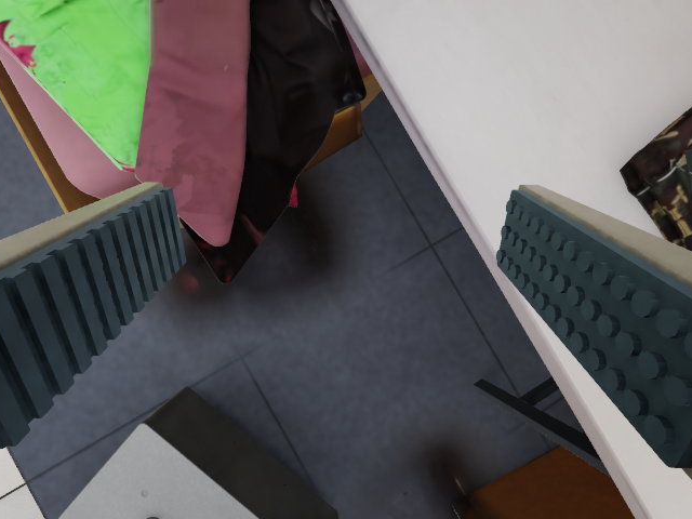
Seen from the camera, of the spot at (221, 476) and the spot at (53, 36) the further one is the spot at (221, 476).
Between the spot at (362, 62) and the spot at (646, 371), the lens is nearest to the spot at (646, 371).
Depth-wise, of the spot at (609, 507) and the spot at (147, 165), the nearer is the spot at (147, 165).
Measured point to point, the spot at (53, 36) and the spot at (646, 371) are 0.440 m apart.
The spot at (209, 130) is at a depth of 0.291 m.
